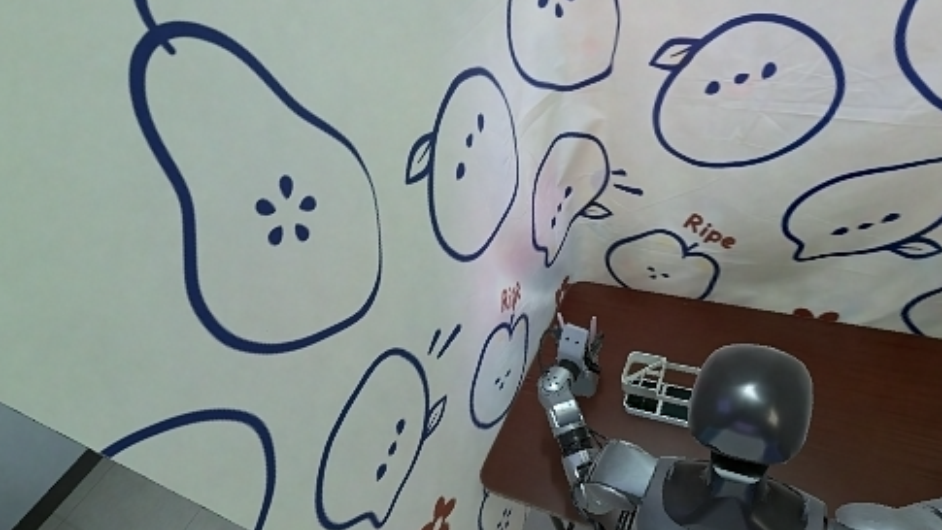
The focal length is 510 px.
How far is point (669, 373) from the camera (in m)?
1.125
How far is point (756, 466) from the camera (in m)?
0.548
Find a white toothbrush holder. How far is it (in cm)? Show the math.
Location: (643, 402)
Endpoints: (650, 417), (665, 357)
Apparent span = sqrt((665 - 650)^2 + (417 - 357)^2) = 62 px
Actual span: about 13.1 cm
Distance from the camera = focal length * actual span / apparent span = 510 * 13.1 / 62 = 107.8 cm
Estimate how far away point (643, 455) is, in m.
0.661
